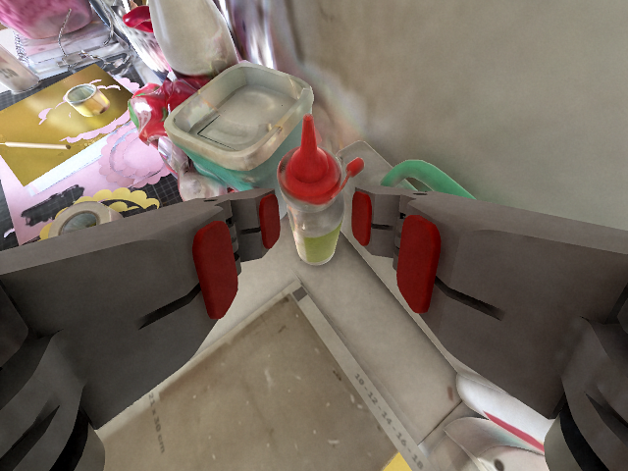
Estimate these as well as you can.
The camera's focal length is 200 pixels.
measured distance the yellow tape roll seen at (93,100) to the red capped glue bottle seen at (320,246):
46.0 centimetres
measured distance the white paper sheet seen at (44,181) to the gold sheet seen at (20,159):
7.0 centimetres
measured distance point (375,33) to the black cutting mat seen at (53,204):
44.9 centimetres
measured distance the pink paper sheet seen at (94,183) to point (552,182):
48.7 centimetres
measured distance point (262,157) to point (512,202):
16.0 centimetres
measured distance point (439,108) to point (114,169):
42.5 centimetres
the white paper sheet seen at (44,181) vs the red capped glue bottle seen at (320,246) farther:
The white paper sheet
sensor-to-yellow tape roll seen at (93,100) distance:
33.1 centimetres
